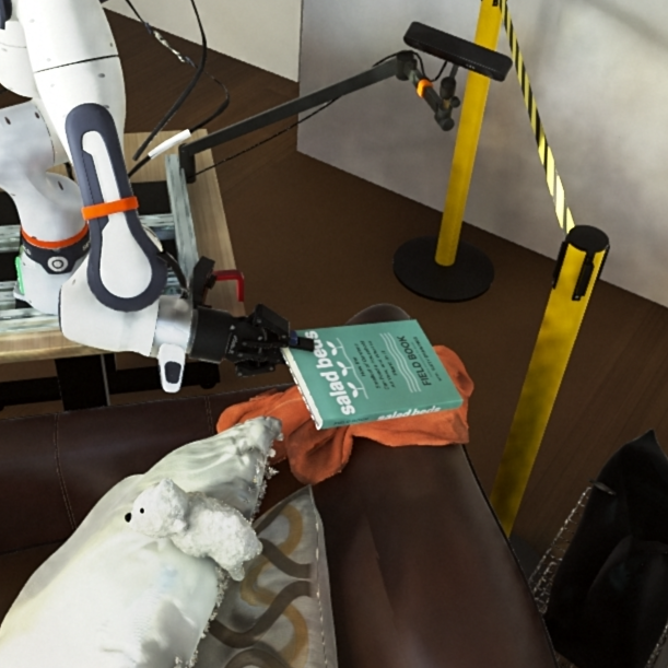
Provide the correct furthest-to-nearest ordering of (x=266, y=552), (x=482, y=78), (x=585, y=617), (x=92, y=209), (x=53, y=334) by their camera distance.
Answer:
(x=482, y=78)
(x=53, y=334)
(x=585, y=617)
(x=266, y=552)
(x=92, y=209)

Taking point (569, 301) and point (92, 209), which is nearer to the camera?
point (92, 209)

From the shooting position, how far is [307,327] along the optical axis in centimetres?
280.9

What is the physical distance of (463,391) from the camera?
151.3 centimetres

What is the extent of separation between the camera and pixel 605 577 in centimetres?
135.2

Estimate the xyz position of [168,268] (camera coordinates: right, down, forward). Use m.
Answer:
(-0.321, -0.128, 1.761)

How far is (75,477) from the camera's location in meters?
1.59

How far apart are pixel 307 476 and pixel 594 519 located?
0.47 metres

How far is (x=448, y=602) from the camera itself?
1.21 m

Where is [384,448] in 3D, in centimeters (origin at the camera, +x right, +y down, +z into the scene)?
(7.6, 17.4, 139.2)

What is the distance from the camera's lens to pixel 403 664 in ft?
3.93

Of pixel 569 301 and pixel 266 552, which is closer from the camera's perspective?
pixel 266 552

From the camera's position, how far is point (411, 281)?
2.97 m

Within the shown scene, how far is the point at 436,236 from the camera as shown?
3.15 m

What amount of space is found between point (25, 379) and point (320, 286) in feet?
3.19

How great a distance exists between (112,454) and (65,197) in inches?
17.80

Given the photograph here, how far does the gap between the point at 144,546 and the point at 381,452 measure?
1.254 feet

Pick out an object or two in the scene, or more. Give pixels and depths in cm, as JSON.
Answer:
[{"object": "barrier stanchion post", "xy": [565, 323], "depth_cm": 157.7}, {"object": "black backpack", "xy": [658, 529], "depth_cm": 134.0}, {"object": "teal book", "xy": [343, 384], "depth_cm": 128.4}, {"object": "white plush bear", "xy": [172, 511], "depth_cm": 117.3}]
